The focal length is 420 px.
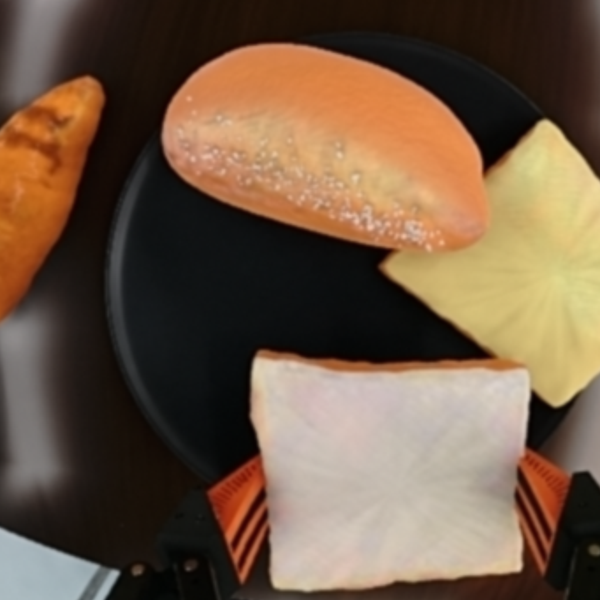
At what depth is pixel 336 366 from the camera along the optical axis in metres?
0.17

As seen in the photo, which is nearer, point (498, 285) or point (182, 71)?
point (498, 285)

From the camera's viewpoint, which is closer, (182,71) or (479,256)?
(479,256)

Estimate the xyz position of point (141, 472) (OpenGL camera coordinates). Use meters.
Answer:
(-0.101, -0.100, -0.234)

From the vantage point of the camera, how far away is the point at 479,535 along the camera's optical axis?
0.508 ft

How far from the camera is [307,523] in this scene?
0.546 ft

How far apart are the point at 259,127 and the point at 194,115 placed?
3.0cm

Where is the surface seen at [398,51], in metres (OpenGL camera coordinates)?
(0.041, 0.122, -0.179)

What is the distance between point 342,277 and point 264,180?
0.07 meters

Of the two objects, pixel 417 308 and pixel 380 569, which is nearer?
pixel 380 569

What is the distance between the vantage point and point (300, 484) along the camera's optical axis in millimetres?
167

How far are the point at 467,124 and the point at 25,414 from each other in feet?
1.02

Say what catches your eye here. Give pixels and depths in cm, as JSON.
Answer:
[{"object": "orange bread roll", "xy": [395, 157], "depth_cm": 12.8}, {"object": "orange croissant", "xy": [29, 215], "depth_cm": 18.6}]

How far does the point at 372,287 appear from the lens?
0.666 feet

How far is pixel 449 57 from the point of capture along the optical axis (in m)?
0.17

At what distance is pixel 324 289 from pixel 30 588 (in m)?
1.91

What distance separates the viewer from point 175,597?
109mm

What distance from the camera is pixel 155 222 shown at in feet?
0.68
